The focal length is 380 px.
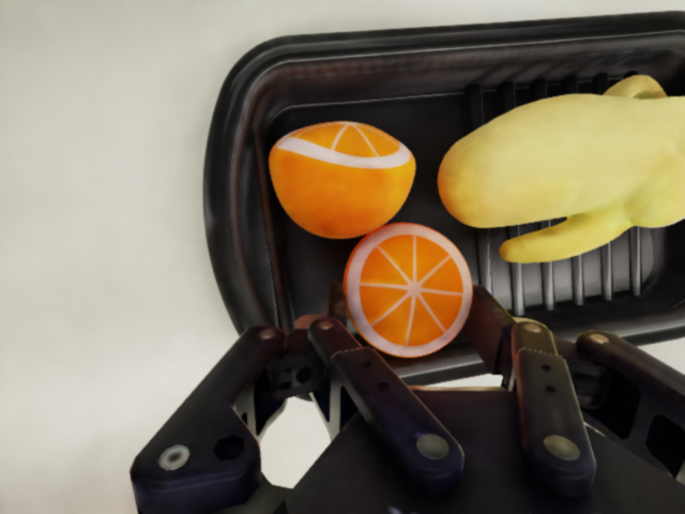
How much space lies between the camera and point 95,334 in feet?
0.580

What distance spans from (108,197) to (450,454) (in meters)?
0.174

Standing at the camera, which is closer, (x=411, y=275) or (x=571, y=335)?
(x=411, y=275)

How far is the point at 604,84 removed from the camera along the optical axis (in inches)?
7.59

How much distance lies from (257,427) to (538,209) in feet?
0.418

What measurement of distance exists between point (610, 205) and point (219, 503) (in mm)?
163

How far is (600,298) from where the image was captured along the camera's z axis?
20.7 cm

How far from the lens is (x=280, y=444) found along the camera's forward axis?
0.194 metres

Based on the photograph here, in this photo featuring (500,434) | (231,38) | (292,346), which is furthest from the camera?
(231,38)

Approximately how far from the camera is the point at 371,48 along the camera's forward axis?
150mm

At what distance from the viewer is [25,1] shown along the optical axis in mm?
159

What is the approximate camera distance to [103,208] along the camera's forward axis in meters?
0.172

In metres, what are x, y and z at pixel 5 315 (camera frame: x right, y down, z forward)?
(-0.152, 0.026, 0.171)

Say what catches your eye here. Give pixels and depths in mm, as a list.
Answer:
- halved toy orange [395,298]: 146 mm

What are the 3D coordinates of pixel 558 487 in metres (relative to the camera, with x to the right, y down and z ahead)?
(0.039, 0.042, 0.069)

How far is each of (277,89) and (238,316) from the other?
3.78 inches

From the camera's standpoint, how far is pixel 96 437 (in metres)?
0.181
